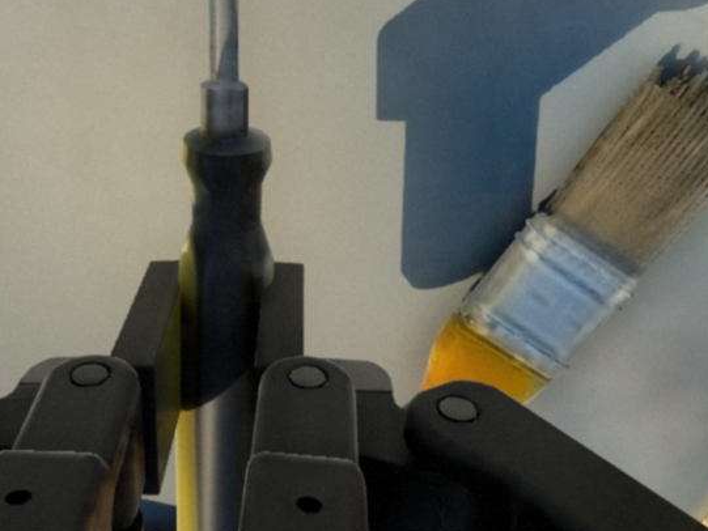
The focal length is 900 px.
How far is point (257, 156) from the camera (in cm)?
14.1
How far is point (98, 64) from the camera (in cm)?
20.0
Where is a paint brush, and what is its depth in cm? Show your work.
Location: (617, 191)
Opposite edges: (542, 210), (635, 287)
Apparent size = √((635 − 542)² + (287 − 210)²) = 121 px
Physical size ≈ 2.5 cm
Distance = focal length × physical size / apparent size = 900 × 2.5 / 121 = 18.6 cm
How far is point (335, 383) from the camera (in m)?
0.113
